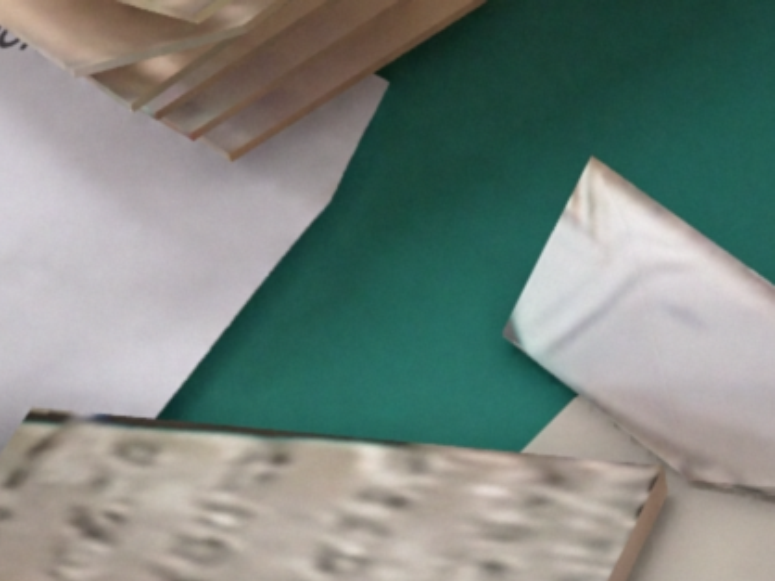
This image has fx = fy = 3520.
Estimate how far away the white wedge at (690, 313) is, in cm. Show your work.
Physical size ≈ 5.0 cm
Edges: (615, 421), (732, 256)
Size in pixels = √((732 - 615)² + (421 - 256)²) = 202 px
Depth = focal length × physical size / size in pixels = 3520 × 5.0 / 202 = 87.1 cm
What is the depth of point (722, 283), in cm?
86.7
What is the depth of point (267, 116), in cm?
98.8
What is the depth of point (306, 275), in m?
0.962
